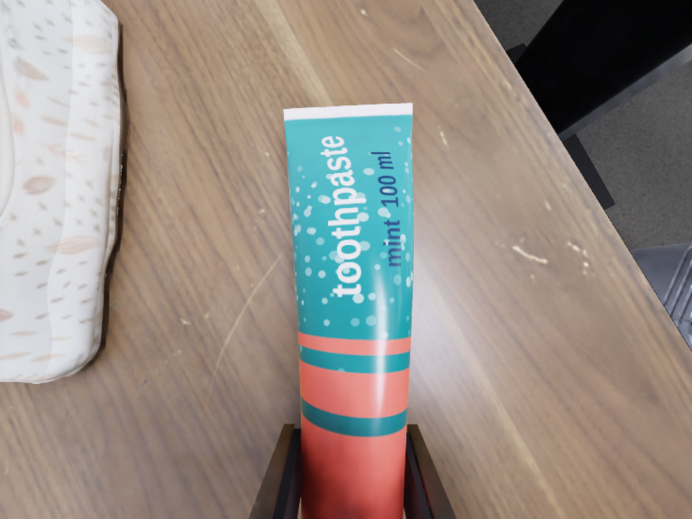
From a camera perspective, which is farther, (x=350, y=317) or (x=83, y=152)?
(x=83, y=152)

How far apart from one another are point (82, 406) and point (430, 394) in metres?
0.186

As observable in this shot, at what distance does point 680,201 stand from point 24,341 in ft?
5.694

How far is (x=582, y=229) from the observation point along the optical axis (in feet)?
0.518

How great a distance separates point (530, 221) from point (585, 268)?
0.040 m

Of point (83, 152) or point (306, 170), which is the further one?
point (83, 152)

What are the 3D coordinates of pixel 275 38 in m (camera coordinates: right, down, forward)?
(-0.042, -0.133, 0.165)

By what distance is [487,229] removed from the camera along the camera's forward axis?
0.157 meters

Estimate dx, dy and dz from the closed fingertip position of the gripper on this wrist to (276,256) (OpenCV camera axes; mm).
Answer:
(-41, -77, 48)

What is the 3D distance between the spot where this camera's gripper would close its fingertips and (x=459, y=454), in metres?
0.077

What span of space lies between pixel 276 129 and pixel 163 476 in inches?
7.79

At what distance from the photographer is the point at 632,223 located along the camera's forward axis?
1.052 metres

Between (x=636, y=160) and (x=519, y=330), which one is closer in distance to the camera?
(x=519, y=330)

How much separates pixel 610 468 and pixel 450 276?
132 mm

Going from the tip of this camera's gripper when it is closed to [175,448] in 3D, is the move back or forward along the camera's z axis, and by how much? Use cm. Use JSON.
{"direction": "forward", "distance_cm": 3.9}

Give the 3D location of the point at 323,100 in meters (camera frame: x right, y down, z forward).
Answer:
(-0.014, -0.094, 0.162)

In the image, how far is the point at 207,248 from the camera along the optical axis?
0.505 ft

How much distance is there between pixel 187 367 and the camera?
149mm

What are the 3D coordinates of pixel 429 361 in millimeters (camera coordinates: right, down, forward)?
(46, 56, 151)

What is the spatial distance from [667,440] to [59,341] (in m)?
0.314

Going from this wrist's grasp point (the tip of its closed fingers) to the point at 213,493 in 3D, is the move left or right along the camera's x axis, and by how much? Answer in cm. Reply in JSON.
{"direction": "left", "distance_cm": 7.1}

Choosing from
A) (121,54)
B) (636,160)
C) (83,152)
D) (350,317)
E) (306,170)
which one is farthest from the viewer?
(636,160)

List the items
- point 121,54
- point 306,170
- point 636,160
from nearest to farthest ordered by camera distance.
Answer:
point 306,170, point 121,54, point 636,160

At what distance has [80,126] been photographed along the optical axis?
133 millimetres

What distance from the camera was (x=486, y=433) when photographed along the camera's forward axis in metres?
0.148

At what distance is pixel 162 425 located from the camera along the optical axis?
146mm

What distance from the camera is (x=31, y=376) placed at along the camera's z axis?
0.124m
